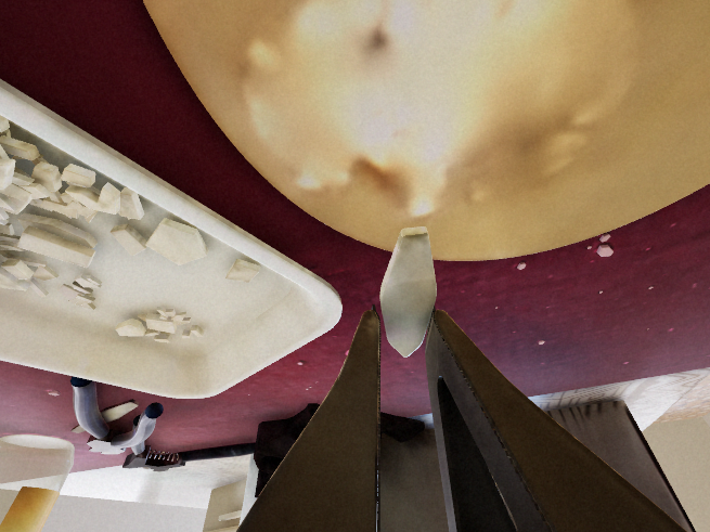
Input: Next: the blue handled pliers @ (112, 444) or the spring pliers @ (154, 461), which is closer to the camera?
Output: It's the blue handled pliers.
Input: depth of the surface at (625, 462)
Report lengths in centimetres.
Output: Around 28.5 centimetres.
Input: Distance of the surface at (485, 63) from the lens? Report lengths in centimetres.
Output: The depth is 8.2 centimetres.
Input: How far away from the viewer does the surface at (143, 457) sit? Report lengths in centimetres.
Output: Roughly 33.9 centimetres from the viewpoint.
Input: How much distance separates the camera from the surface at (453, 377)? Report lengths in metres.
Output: About 0.069 metres.
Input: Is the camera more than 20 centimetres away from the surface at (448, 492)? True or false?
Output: False.
